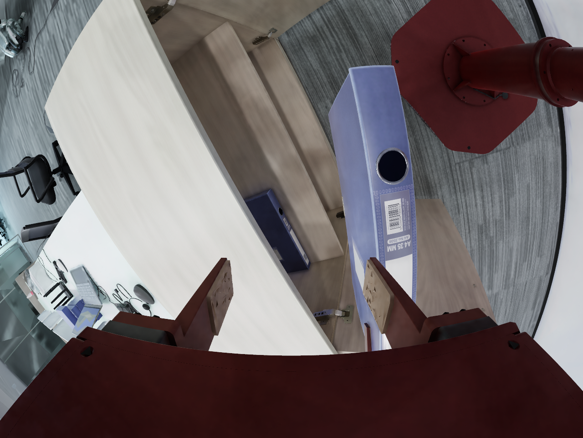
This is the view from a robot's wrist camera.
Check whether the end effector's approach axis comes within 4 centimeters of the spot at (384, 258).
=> no
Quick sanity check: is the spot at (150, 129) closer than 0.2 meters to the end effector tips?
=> no
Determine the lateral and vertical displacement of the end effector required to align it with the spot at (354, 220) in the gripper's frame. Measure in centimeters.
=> right: 7.5 centimeters, then down: 1.6 centimeters
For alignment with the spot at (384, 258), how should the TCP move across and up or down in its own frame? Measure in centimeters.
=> right: 7.2 centimeters, then down: 1.5 centimeters
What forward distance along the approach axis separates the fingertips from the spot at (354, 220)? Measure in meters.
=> roughly 0.175 meters
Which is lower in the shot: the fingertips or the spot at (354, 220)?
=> the fingertips
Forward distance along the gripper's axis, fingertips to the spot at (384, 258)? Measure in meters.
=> roughly 0.056 meters
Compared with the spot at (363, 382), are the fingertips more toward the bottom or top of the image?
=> top
